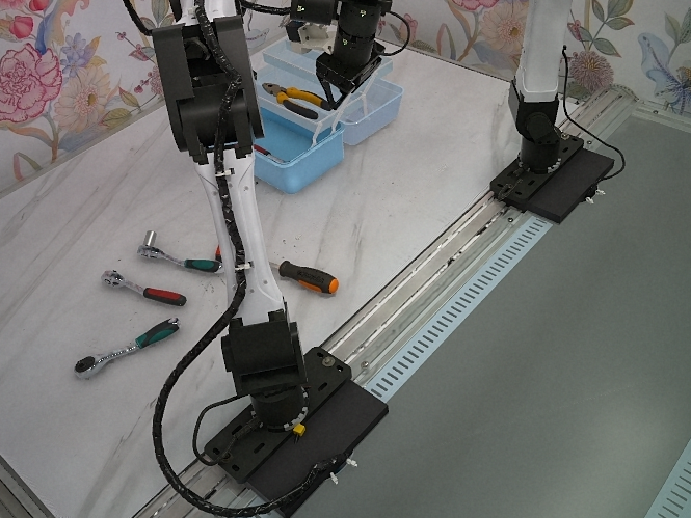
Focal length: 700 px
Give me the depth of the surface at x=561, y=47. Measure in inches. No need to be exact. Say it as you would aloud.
Thirty-nine inches
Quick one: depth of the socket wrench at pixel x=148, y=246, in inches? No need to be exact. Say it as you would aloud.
Forty-four inches
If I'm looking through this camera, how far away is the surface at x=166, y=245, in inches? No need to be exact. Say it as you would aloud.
Forty-five inches
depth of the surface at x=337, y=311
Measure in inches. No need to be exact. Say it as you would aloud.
Forty inches
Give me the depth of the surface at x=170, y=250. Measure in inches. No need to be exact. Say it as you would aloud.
Forty-five inches
